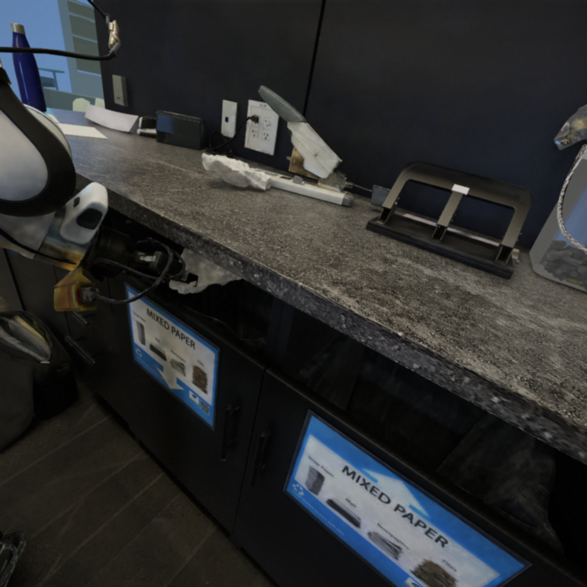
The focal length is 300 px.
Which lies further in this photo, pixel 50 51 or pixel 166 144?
pixel 166 144

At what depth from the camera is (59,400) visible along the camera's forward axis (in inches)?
40.38

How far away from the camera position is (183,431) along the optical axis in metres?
0.729

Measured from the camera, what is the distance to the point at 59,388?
0.994 m

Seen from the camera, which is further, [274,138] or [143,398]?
[274,138]

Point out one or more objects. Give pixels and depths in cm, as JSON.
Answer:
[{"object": "black desktop accessory", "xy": [441, 180], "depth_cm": 57.8}, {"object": "white paper sheet", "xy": [79, 128], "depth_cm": 99.4}, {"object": "long white folded card", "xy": [117, 119], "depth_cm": 113.0}, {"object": "crumpled white paper", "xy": [243, 172], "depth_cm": 66.8}]

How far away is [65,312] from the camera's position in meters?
0.947

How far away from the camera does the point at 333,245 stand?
19.47 inches

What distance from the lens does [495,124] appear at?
0.691 metres

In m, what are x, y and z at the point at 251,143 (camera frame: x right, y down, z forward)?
(-0.150, -0.535, 1.069)

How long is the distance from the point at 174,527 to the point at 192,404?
46.2cm

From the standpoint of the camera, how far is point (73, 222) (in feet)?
1.284

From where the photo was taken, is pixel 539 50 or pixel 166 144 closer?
pixel 539 50

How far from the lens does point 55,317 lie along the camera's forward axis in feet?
3.348

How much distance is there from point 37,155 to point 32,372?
36.27 inches

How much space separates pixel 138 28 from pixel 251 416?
1539mm

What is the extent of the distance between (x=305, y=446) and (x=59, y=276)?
0.853m

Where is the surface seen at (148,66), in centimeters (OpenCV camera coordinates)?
(-60.0, -93.6, 123.6)
